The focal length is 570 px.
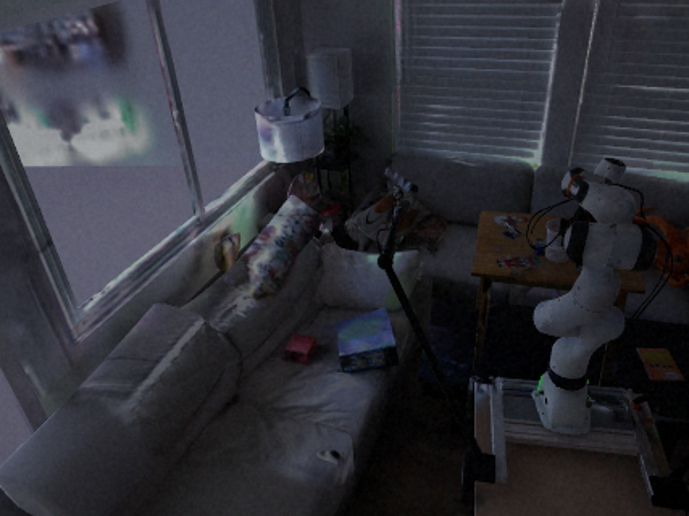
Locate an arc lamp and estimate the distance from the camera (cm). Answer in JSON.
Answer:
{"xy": [286, 136], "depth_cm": 292.5}

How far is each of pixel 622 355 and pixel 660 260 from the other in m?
0.668

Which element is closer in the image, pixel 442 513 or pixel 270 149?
pixel 442 513

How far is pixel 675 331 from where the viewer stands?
2623 mm

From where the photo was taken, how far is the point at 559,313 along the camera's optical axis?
1.658 m

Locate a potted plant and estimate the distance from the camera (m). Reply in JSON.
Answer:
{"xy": [341, 157], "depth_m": 3.751}

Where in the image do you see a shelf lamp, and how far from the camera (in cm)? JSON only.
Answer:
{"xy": [325, 76], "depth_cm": 341.9}

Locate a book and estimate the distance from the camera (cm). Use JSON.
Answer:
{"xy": [654, 363], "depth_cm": 244.6}

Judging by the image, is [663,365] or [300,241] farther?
[300,241]

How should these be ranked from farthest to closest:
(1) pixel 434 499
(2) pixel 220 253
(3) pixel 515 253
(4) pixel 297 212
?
(4) pixel 297 212 → (2) pixel 220 253 → (1) pixel 434 499 → (3) pixel 515 253

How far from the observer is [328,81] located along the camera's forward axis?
342.7 cm

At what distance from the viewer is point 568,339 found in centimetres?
178.5

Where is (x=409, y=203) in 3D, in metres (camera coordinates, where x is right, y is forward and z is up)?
(0.388, 3.420, 0.326)

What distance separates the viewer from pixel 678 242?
284.4 cm

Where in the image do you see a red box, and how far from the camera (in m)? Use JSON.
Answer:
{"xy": [307, 344], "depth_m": 2.678}

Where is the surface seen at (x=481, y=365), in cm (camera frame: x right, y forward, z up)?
(60.5, 251.0, -47.3)

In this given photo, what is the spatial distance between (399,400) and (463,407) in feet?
1.138

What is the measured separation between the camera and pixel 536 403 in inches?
73.89

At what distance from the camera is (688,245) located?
277.0cm

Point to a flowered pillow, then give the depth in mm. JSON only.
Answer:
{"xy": [297, 221], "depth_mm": 3000}

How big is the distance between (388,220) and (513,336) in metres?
1.010

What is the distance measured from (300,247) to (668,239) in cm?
185.9

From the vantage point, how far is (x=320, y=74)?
3426 mm
